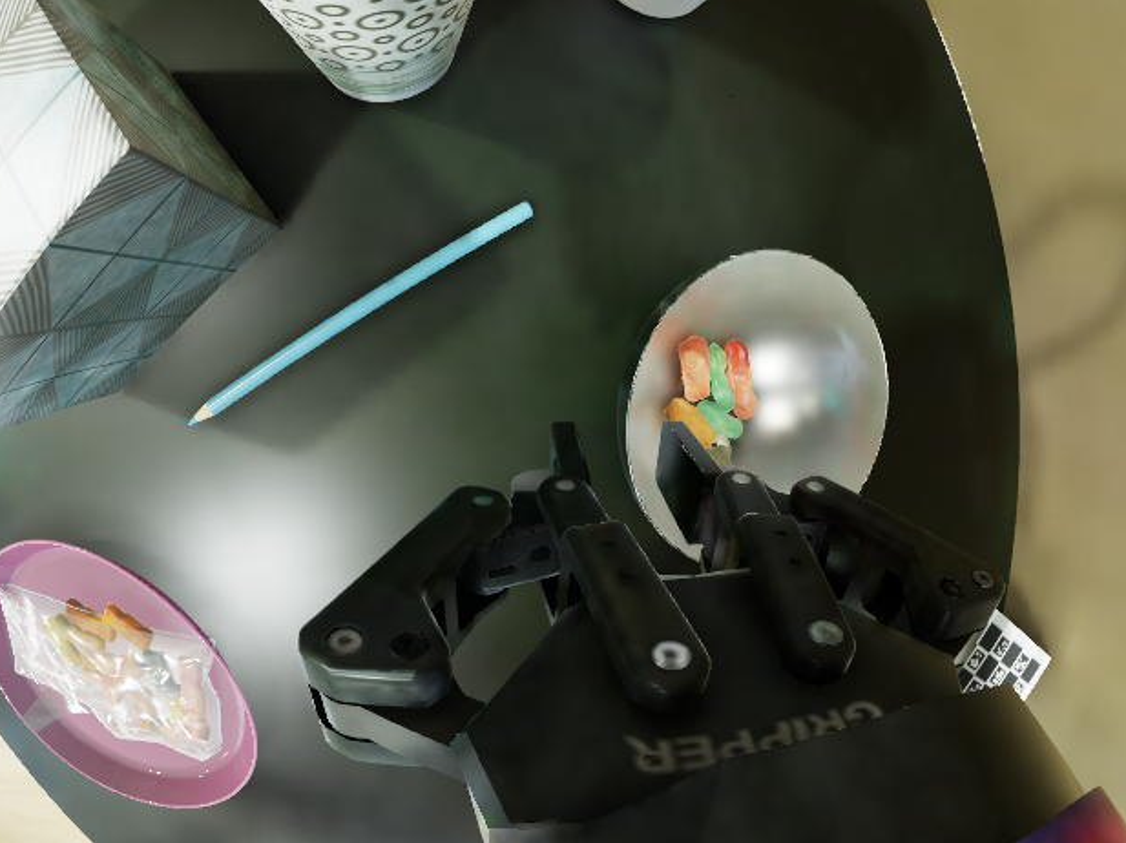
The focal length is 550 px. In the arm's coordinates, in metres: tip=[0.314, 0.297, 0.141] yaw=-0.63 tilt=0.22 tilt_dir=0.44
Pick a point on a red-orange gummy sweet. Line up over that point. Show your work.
Red-orange gummy sweet: pixel (736, 371)
Going straight down, the gripper lands at: (563, 409)
Error right in the picture ~ 0.079 m
Error up in the picture ~ 0.017 m
Picture right, in the arm's axes = (cos(yaw), sin(yaw)) = (cos(-0.63), sin(-0.63)) = (0.808, -0.589)
Picture up, in the arm's axes = (-sin(yaw), cos(yaw)) = (0.589, 0.808)
Move = error right * picture right + error up * picture up = 0.079 * (0.808, -0.589) + 0.017 * (0.589, 0.808) = (0.074, -0.033) m
Goal = tip + move = (0.314, 0.297) + (0.074, -0.033) = (0.388, 0.264) m
Distance to move = sqrt(0.074**2 + (-0.033)**2) = 0.081 m
Already lined up (within 0.02 m)? 0.081 >= 0.02, so no
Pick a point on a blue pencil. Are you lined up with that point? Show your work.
Blue pencil: pixel (274, 365)
Going straight down, the gripper lands at: (563, 409)
Error right in the picture ~ -0.122 m
Error up in the picture ~ 0.020 m
Picture right, in the arm's axes = (cos(yaw), sin(yaw)) = (cos(-0.63), sin(-0.63)) = (0.808, -0.589)
Picture up, in the arm's axes = (-sin(yaw), cos(yaw)) = (0.589, 0.808)
Move = error right * picture right + error up * picture up = -0.122 * (0.808, -0.589) + 0.020 * (0.589, 0.808) = (-0.087, 0.088) m
Goal = tip + move = (0.314, 0.297) + (-0.087, 0.088) = (0.227, 0.385) m
Distance to move = sqrt((-0.087)**2 + 0.088**2) = 0.124 m
Lined up (within 0.02 m)? 0.124 >= 0.02, so no
